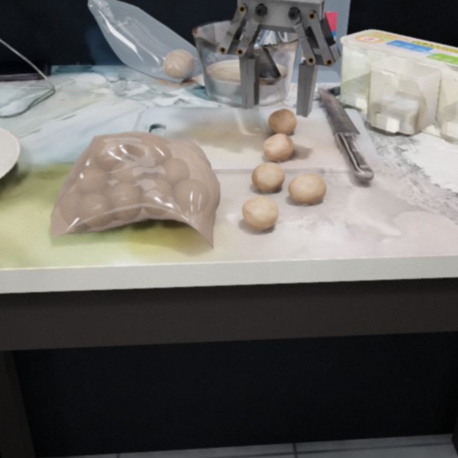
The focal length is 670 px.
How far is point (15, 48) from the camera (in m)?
1.063
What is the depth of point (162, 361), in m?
1.421
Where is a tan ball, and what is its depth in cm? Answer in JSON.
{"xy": [267, 210], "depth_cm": 62.5}
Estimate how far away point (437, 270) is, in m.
0.623
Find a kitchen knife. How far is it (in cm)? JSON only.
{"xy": [356, 162], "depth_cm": 74.0}
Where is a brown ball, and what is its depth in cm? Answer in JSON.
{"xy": [275, 146], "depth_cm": 75.2}
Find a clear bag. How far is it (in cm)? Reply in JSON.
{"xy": [123, 28], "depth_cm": 97.0}
